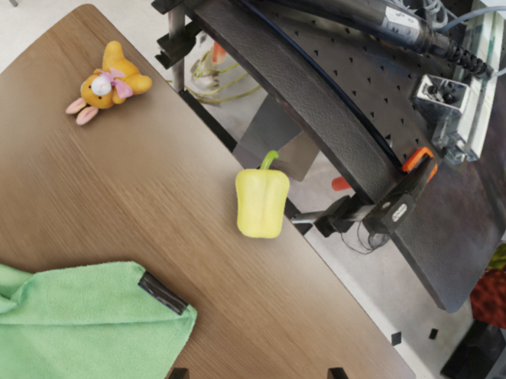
Measured from the fingertips, the spot at (x=78, y=264) is 20 cm away.
The planar move that aligns the end effector with the grey cable at (x=479, y=11) is 20 cm to the right and 27 cm up.
Depth aside, aligning with the spot at (x=324, y=120) needs a move of 6 cm to the right and 17 cm up.
In the end effector's own frame, reaching the spot at (x=319, y=140) takes a move of 6 cm to the right, 15 cm up and 11 cm forward.
Aligning the TCP with the green cloth at (x=68, y=351) requires a shift to the left.
